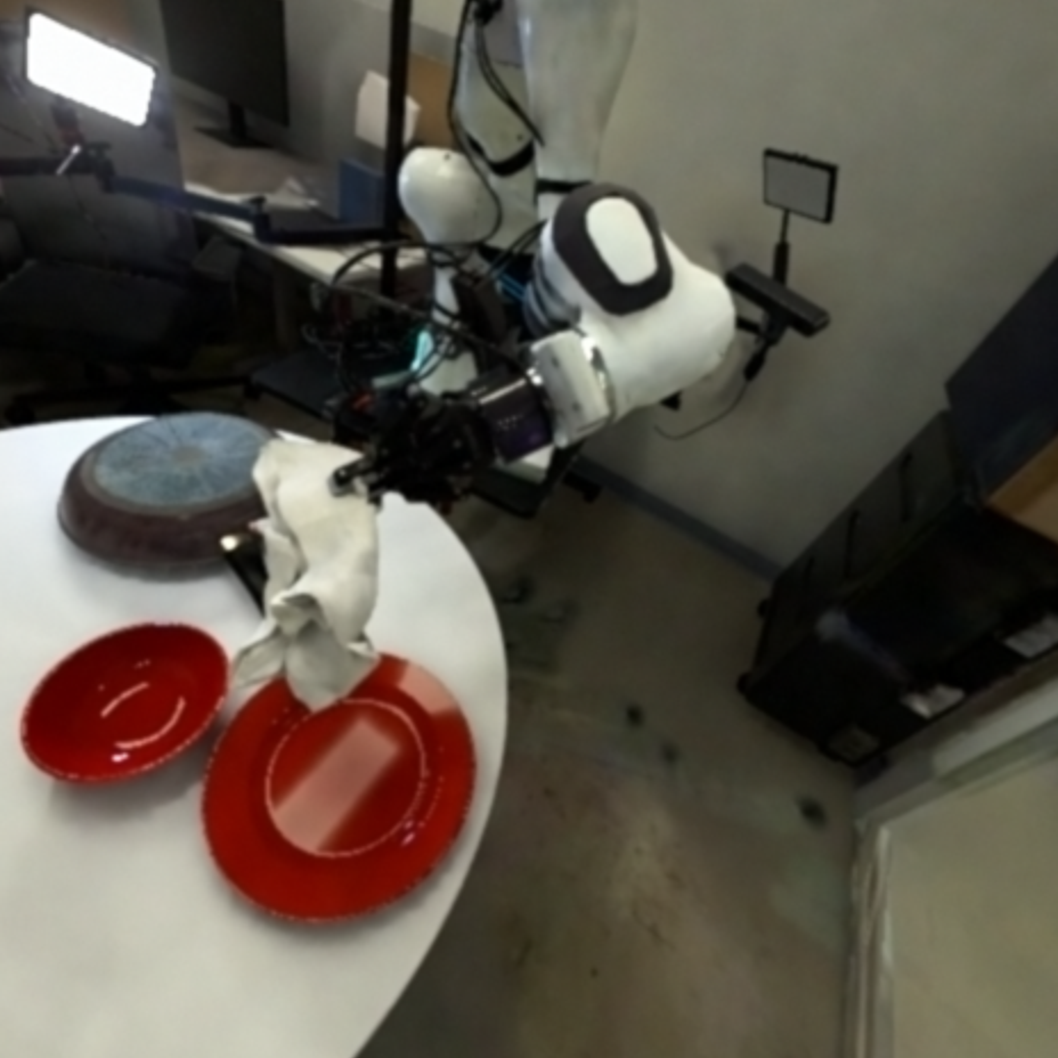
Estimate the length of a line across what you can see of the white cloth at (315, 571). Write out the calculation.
Physical size ≈ 20.0 cm
Opposite edges: (299, 699), (332, 444)
Size in the image = sqrt((332 - 299)^2 + (699 - 444)^2) = 257 px
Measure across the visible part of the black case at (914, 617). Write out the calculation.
Physical size ≈ 59.9 cm
Opposite edges: (823, 529), (989, 690)
Size in the image = sqrt((989 - 823)^2 + (690 - 529)^2) = 231 px
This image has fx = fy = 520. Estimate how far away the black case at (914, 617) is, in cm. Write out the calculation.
Depth = focal length * physical size / size in the image = 520 * 59.9 / 231 = 134.8 cm
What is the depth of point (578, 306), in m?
0.427
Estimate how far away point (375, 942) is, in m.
0.466
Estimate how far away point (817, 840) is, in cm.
139.3
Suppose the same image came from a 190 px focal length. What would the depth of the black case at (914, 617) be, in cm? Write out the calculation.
Depth = focal length * physical size / size in the image = 190 * 59.9 / 231 = 49.3 cm
